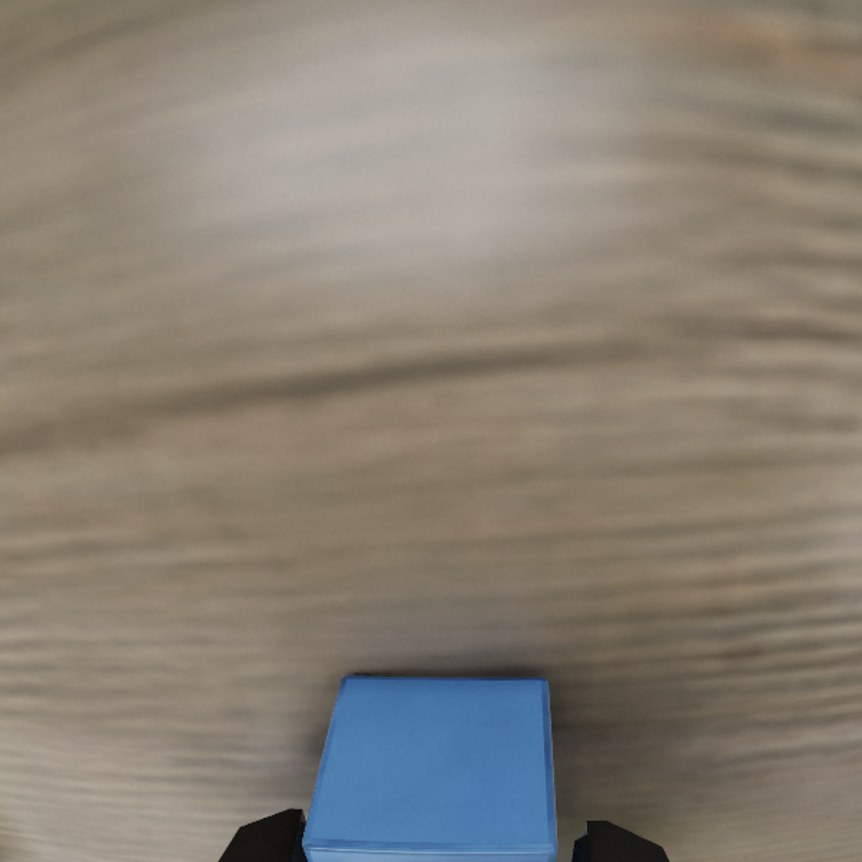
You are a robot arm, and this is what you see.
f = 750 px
- Tell me the sideways offset of point <79, 445> relative to the end effector. Measure in mm.
- 44 mm left.
- Would the hand remain short of point <79, 445> following a 29 mm forward move along its axis? (Y/N)
- N.
- Is point <194, 9> on the gripper's right or left side?
- Left.
- Given the gripper's current pointing direction, how far ahead of the fingertips is point <194, 9> in mm?
- 14 mm.
